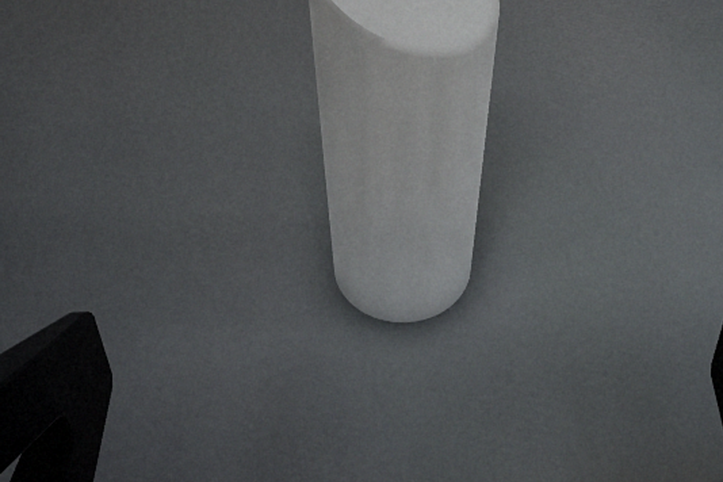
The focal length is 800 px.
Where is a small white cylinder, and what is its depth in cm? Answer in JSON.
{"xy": [433, 27], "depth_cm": 13.5}
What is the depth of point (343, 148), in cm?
15.4
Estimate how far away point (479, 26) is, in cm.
13.9
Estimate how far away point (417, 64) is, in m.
0.134
